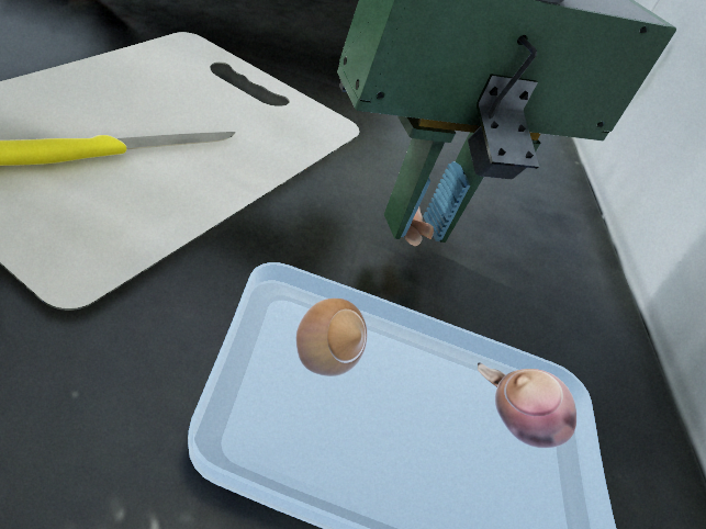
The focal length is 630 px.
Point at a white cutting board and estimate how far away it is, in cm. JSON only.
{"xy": [34, 222], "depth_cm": 35.7}
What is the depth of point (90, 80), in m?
0.50
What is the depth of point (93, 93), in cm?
48.2
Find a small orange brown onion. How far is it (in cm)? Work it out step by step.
Position in the image: (331, 339)
Edges: (331, 298), (331, 376)
Size in pixels = 376 - 298 = 78 px
True size ≈ 3.7 cm
Distance from the camera = focal length * true size / size in pixels = 630 * 3.7 / 78 = 29.9 cm
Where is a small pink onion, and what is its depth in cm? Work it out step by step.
Position in the image: (541, 403)
Edges: (521, 442), (530, 369)
Size in pixels = sqrt((530 - 521)^2 + (442 - 369)^2) = 74 px
True size ≈ 3.5 cm
Distance from the camera = focal length * true size / size in pixels = 630 * 3.5 / 74 = 29.8 cm
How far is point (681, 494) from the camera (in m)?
0.32
